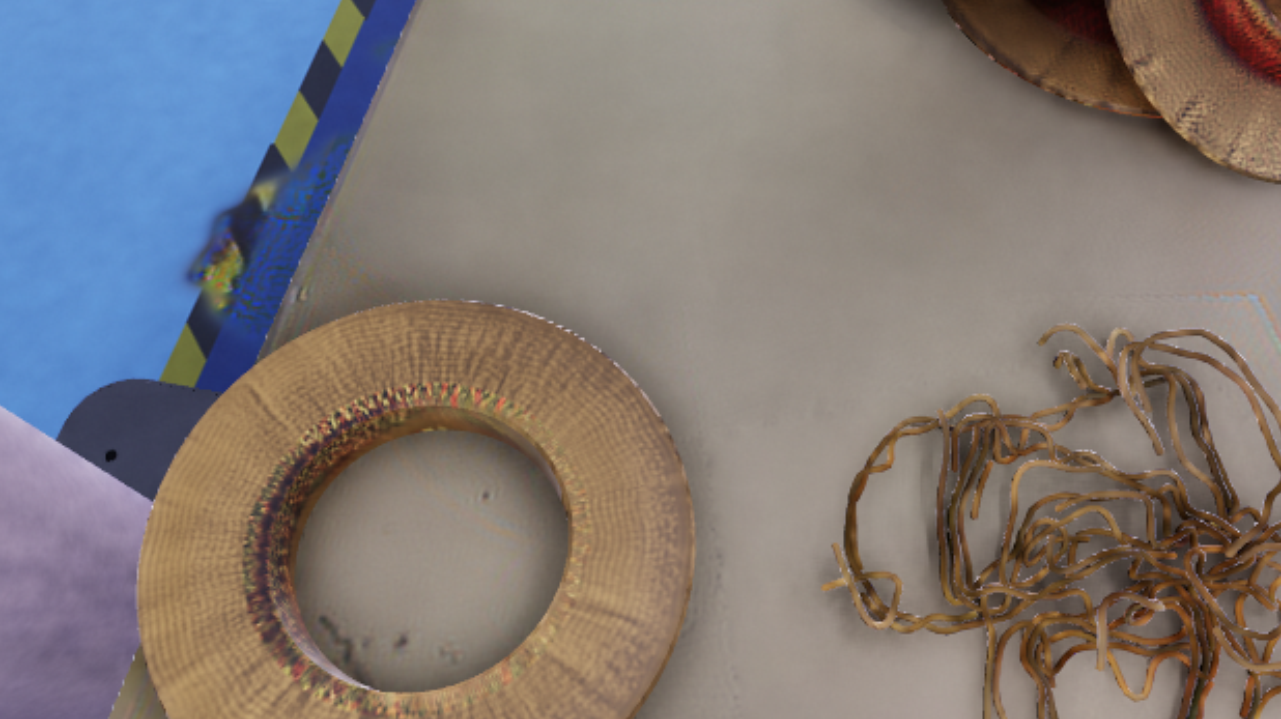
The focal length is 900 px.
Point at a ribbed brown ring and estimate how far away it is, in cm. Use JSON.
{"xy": [425, 367], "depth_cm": 23.6}
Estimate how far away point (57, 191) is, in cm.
125.4
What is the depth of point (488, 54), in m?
0.30
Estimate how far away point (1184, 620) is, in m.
0.22
